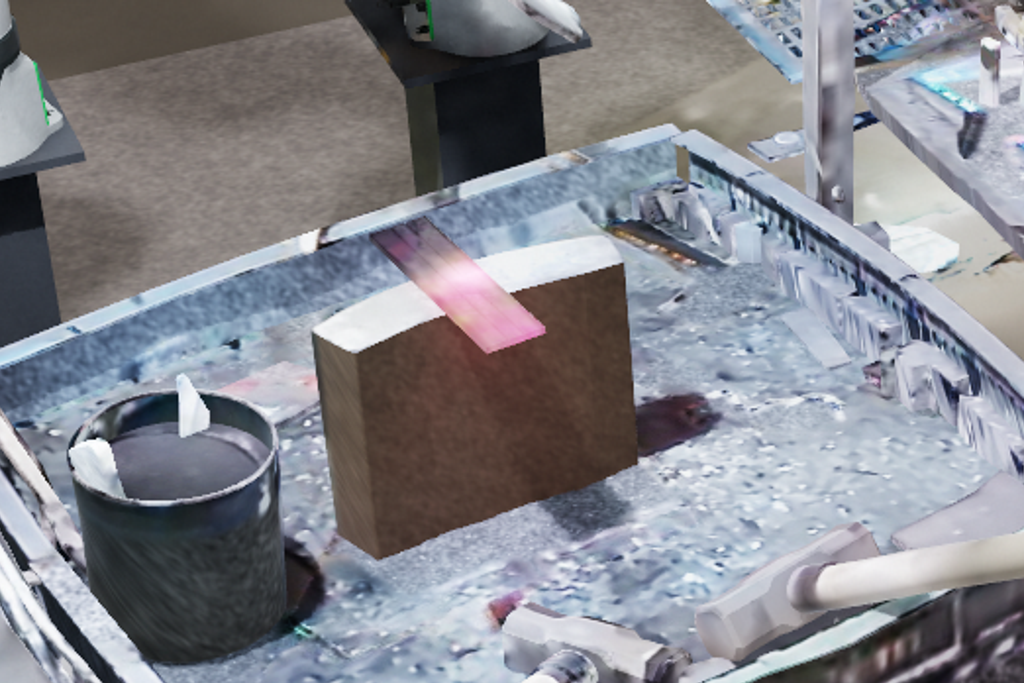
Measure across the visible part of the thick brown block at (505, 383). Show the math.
Physical size ≈ 32.5 cm
Opposite edges: (325, 444), (629, 342)
Size in pixels = √((629 - 325)² + (444 - 342)²) = 321 px
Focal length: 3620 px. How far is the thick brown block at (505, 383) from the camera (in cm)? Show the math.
Depth = focal length · physical size / size in pixels = 3620 · 32.5 / 321 = 366.5 cm
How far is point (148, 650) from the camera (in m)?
3.502
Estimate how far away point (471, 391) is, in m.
3.592
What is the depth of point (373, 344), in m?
3.496
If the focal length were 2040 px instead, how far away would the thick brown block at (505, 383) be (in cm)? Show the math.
Depth = focal length · physical size / size in pixels = 2040 · 32.5 / 321 = 206.5 cm
